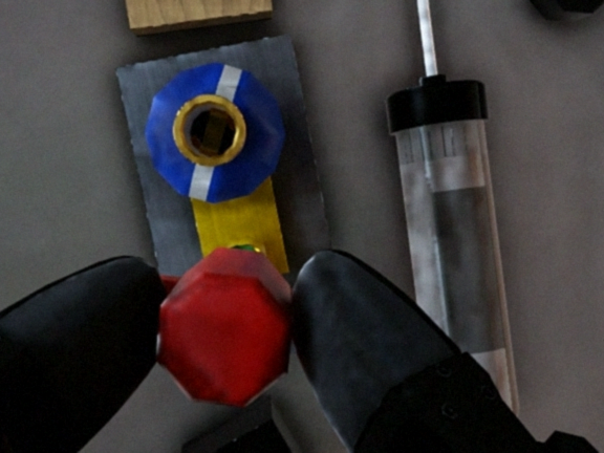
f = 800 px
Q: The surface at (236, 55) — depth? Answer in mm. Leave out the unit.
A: 314
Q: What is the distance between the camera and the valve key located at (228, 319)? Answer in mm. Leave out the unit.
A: 130
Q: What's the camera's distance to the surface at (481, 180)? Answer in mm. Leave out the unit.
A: 307
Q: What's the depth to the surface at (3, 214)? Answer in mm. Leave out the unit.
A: 333
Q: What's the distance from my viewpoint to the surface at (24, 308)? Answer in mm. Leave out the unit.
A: 126
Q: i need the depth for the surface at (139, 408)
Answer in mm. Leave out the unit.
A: 344
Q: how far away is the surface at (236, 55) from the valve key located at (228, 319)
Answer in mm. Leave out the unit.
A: 203
